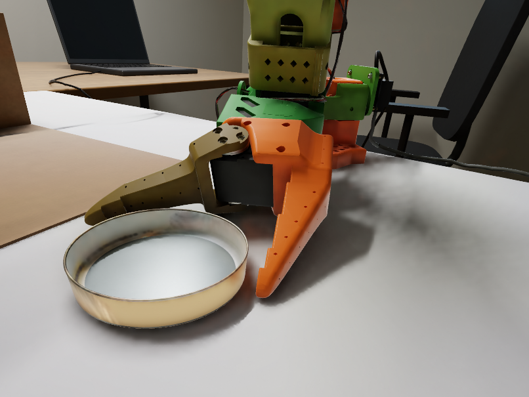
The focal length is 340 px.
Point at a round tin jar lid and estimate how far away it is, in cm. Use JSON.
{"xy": [151, 258], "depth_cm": 16.1}
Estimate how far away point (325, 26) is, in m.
0.202
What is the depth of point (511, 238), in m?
0.205
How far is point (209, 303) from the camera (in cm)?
12.7
